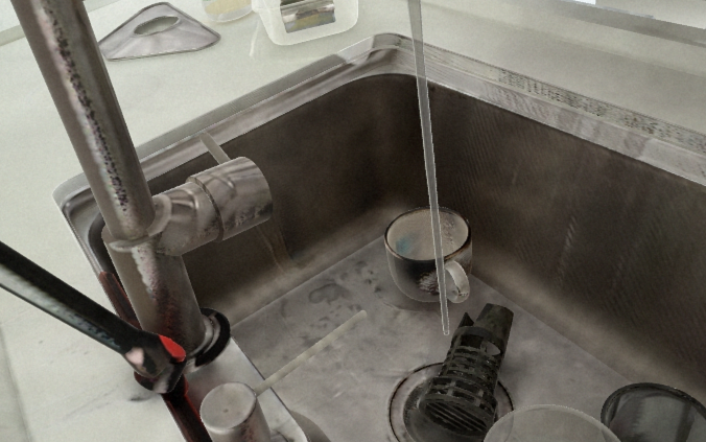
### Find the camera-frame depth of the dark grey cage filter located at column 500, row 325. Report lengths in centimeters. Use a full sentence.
The distance from the camera to the dark grey cage filter located at column 500, row 325 is 56.1 cm.

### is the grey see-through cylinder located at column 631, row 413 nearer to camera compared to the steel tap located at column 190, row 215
Nope.

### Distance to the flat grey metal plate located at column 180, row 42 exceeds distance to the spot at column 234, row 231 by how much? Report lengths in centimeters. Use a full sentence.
The front-to-back separation from the spot at column 234, row 231 back to the flat grey metal plate located at column 180, row 42 is 41.4 cm.

